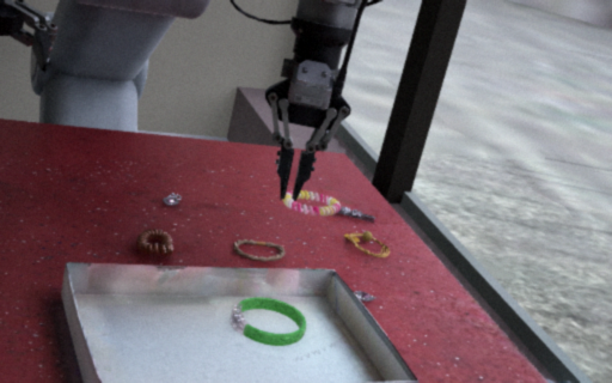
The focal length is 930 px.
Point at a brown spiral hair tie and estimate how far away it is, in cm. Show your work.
Location: (166, 249)
Edges: (136, 239), (171, 243)
Span in pixels = √((171 - 136)² + (243 - 239)²) = 35 px
Actual span ≈ 4.0 cm
Distance = focal length × actual span / span in pixels = 930 × 4.0 / 35 = 106.3 cm
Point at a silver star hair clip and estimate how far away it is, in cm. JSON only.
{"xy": [352, 213], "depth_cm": 127.4}
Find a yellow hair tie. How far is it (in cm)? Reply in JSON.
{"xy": [365, 233], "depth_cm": 120.9}
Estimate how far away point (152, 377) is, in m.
0.831
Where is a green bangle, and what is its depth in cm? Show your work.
Location: (242, 328)
Edges: (232, 314), (305, 329)
Span in pixels = √((305 - 232)² + (329 - 314)²) = 75 px
Actual span ≈ 7.6 cm
Distance = focal length × actual span / span in pixels = 930 × 7.6 / 75 = 94.2 cm
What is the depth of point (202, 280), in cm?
98.0
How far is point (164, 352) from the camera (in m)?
0.873
